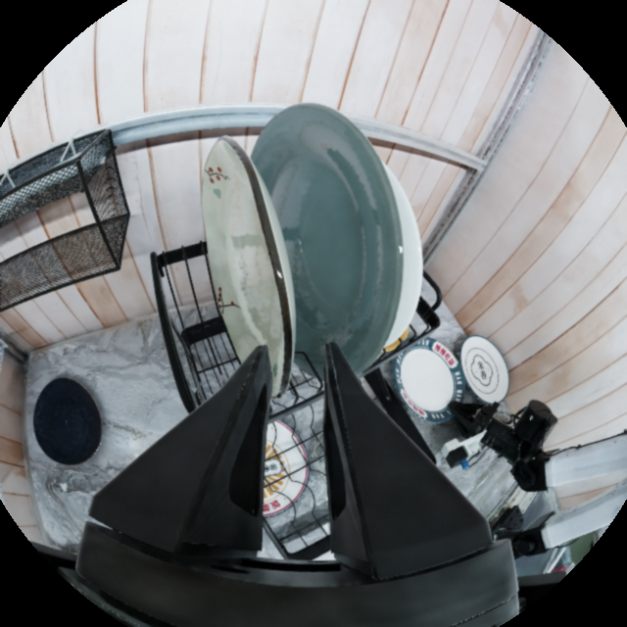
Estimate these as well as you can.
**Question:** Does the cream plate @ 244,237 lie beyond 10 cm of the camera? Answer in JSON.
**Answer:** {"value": true}

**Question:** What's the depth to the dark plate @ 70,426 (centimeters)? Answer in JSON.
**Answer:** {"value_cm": 27.3}

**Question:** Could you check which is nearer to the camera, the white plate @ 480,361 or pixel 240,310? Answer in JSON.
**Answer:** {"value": "pixel 240,310"}

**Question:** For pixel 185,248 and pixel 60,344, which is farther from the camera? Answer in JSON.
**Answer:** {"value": "pixel 60,344"}

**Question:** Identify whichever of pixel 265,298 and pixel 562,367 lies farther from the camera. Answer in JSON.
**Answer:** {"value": "pixel 562,367"}

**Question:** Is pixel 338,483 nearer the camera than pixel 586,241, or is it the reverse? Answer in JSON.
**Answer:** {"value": "pixel 338,483"}

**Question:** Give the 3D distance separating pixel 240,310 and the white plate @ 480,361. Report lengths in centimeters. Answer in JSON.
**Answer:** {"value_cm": 62.1}

